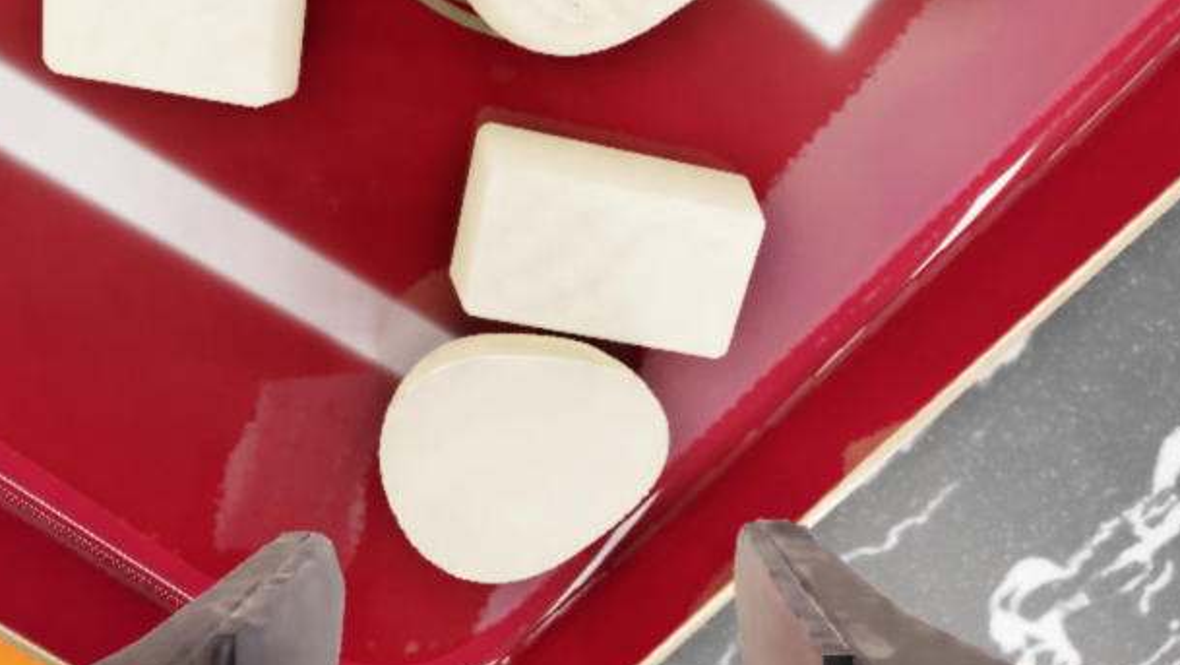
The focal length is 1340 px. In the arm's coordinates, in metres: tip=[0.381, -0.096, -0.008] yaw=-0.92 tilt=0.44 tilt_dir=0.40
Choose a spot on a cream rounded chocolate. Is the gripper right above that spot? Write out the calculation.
Cream rounded chocolate: at (504, 435)
Spot straight below the gripper: (521, 407)
Offset right in the image ≈ -0.002 m
Offset up in the image ≈ -0.003 m
Image right, in the arm's axes = (cos(yaw), sin(yaw)) = (cos(-0.92), sin(-0.92)) = (0.606, -0.796)
Image up, in the arm's axes = (-sin(yaw), cos(yaw)) = (0.796, 0.606)
Move = offset right × image right + offset up × image up = -0.002 × (0.606, -0.796) + (-0.003) × (0.796, 0.606) = (-0.004, 0.000) m
Goal = tip + move = (0.381, -0.096) + (-0.004, 0.000) = (0.377, -0.096) m
Length of the move = √((-0.004)² + 0.000²) = 0.004 m
Lined up (within 0.02 m)? 0.004 < 0.02, so yes
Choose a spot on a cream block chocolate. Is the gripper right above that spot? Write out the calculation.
Cream block chocolate: at (601, 223)
Spot straight below the gripper: (521, 407)
Offset right in the image ≈ 0.011 m
Offset up in the image ≈ 0.022 m
Image right, in the arm's axes = (cos(yaw), sin(yaw)) = (cos(-0.92), sin(-0.92)) = (0.606, -0.796)
Image up, in the arm's axes = (-sin(yaw), cos(yaw)) = (0.796, 0.606)
Move = offset right × image right + offset up × image up = 0.011 × (0.606, -0.796) + 0.022 × (0.796, 0.606) = (0.024, 0.005) m
Goal = tip + move = (0.381, -0.096) + (0.024, 0.005) = (0.405, -0.091) m
Length of the move = √(0.024² + 0.005²) = 0.025 m
Lined up (within 0.02 m)? 0.025 ≥ 0.02, so no
